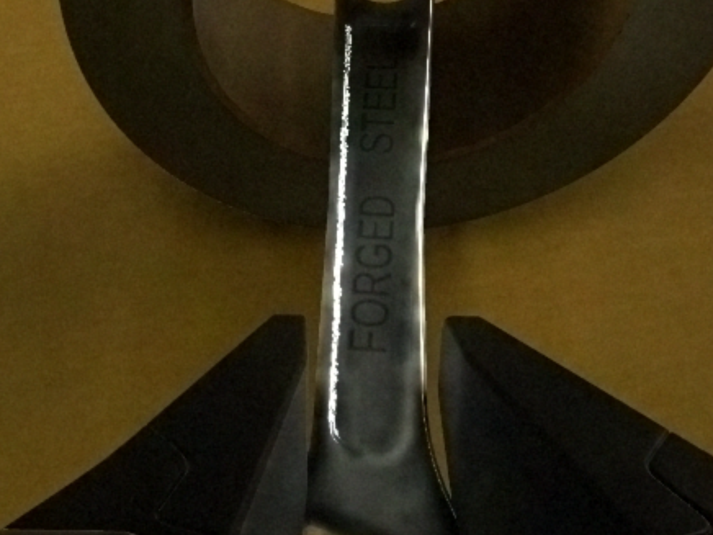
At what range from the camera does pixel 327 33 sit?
22.2 cm

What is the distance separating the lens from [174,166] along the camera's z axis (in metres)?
0.195

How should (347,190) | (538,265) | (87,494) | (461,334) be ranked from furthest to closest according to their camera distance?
(538,265), (347,190), (461,334), (87,494)

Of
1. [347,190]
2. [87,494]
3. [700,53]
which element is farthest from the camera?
[700,53]

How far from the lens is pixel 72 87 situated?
9.57 inches

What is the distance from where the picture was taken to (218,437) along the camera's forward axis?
0.238ft

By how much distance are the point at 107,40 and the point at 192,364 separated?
0.218 feet

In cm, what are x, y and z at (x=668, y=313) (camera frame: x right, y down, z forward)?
(6.5, 1.0, 20.7)

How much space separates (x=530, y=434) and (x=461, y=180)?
0.132 m

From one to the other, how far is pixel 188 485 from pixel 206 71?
0.125 m

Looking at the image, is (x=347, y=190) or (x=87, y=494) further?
(x=347, y=190)

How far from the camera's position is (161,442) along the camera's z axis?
0.071 m

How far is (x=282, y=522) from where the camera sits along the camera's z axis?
0.265 feet

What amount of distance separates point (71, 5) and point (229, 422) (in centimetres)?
11.3

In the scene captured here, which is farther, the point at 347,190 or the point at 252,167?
the point at 252,167

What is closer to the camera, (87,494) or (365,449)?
(87,494)

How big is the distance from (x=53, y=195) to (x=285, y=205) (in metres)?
0.058

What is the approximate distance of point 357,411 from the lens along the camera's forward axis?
0.359 ft

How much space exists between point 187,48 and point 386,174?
0.060 meters

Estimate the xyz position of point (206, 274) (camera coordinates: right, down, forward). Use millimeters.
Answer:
(-33, 1, 206)

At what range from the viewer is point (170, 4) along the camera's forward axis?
164 mm

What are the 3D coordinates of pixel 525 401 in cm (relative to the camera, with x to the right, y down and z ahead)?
(1.4, 1.1, 8.2)

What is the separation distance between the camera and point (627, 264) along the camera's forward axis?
0.215 meters
